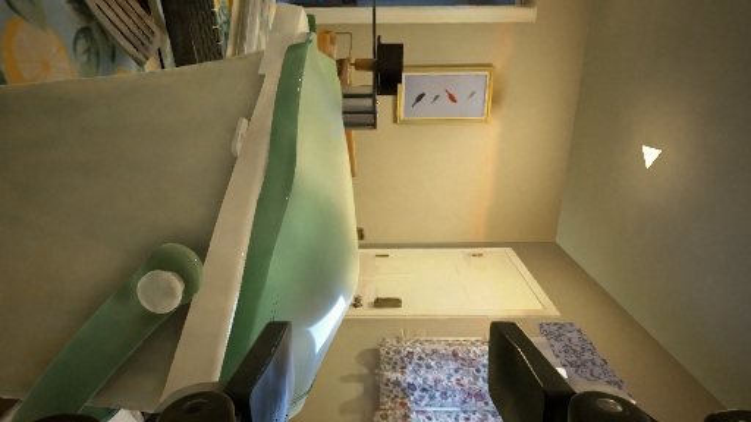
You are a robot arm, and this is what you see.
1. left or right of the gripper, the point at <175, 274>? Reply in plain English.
To bring the tool in line with the point at <175, 274>, nudge it left.
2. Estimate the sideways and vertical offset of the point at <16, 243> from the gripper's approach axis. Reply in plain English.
To center the point at <16, 243> on the tool axis, the gripper moves 14.6 cm left and 2.2 cm up.
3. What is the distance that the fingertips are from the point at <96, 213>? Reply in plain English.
The point at <96, 213> lies roughly 12.6 cm from the fingertips.
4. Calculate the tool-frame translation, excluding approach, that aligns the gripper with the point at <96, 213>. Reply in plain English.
To center the point at <96, 213> on the tool axis, the gripper moves 11.3 cm left and 3.5 cm up.
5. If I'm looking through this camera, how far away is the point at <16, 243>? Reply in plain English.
The point at <16, 243> sits 15.7 cm from the camera.
